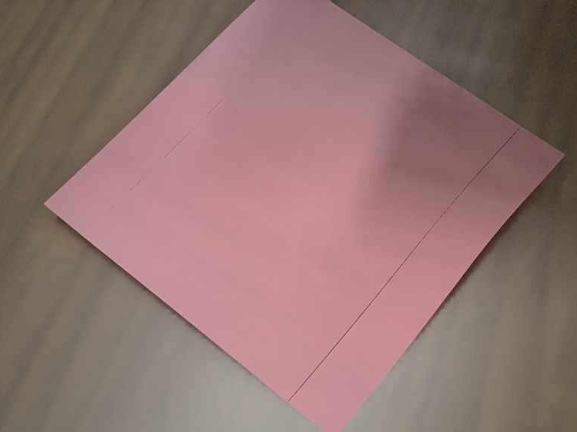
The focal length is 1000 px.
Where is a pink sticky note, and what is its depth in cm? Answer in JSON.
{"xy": [232, 214], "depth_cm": 20.3}
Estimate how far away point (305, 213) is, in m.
0.20
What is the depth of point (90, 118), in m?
0.22
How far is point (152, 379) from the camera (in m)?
0.19
